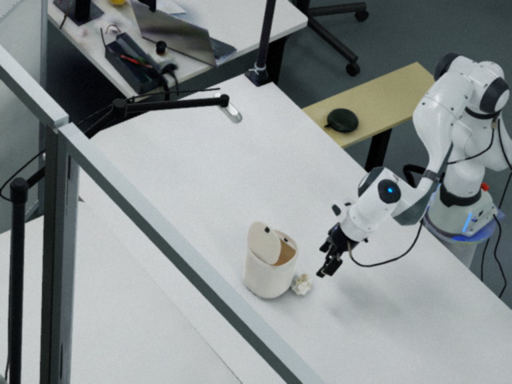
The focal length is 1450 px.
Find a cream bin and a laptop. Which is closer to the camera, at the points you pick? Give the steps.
Cream bin: at (279, 253), depth: about 383.8 cm
Laptop: at (158, 24), depth: about 463.3 cm
Compare the depths: 383.8 < 463.3
Answer: cream bin
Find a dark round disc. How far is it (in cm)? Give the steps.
Position in the image: (339, 119)
Edges: (328, 115), (357, 125)
Apparent span = sqrt((357 - 328)^2 + (125 - 115)^2) = 31 px
True span: about 10.0 cm
Depth = focal length * true span / apparent span = 1450 * 10.0 / 31 = 467.7 cm
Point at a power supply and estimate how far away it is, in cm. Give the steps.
Position in the image: (138, 69)
Edges: (116, 69), (135, 52)
Apparent span = sqrt((135 - 116)^2 + (69 - 52)^2) = 25 px
True span: about 8.2 cm
Depth = focal length * true span / apparent span = 1450 * 8.2 / 25 = 475.6 cm
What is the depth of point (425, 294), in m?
4.067
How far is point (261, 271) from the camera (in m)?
3.902
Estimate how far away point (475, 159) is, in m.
4.216
